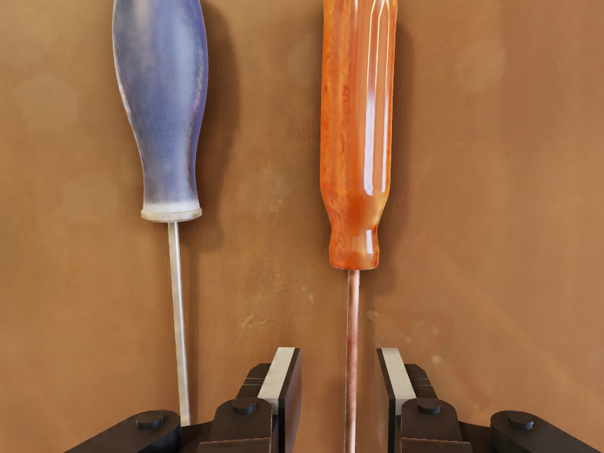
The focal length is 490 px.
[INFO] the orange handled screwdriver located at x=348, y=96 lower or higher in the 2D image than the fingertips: higher
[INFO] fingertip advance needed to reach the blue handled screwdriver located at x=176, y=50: 0.010 m
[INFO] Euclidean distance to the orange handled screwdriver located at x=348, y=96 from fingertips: 0.088 m
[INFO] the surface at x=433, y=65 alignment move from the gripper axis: right by 0.034 m; up by 0.101 m
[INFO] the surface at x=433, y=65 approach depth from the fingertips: 0.036 m
